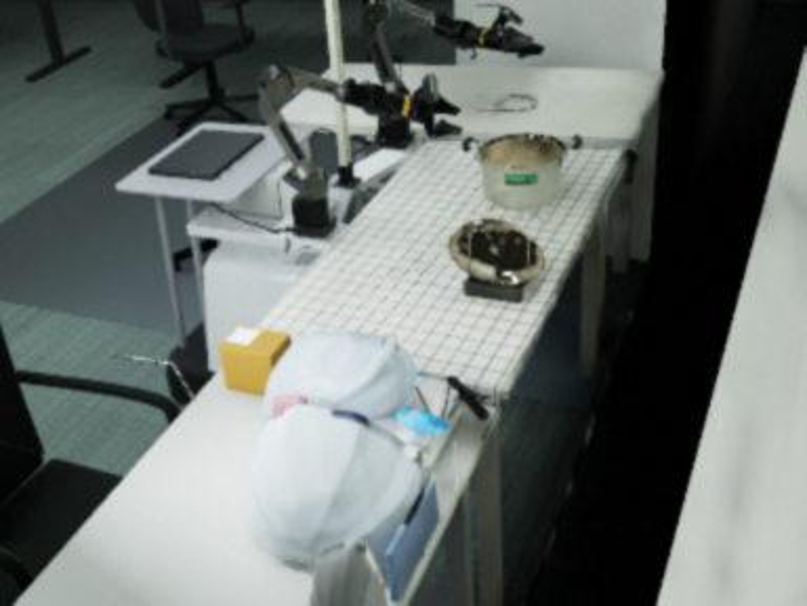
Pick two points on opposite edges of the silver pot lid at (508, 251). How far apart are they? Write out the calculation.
Physical size ≈ 20.5 cm
Opposite edges: (449, 251), (541, 251)
Apparent size = 541 − 449 = 92 px
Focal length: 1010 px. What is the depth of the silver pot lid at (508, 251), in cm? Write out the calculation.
Depth = focal length × physical size ÷ apparent size = 1010 × 20.5 ÷ 92 = 225.1 cm
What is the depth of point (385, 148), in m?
3.102
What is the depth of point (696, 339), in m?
3.334
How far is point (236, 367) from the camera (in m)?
2.086
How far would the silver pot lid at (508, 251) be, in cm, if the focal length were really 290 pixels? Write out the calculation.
Depth = focal length × physical size ÷ apparent size = 290 × 20.5 ÷ 92 = 64.6 cm
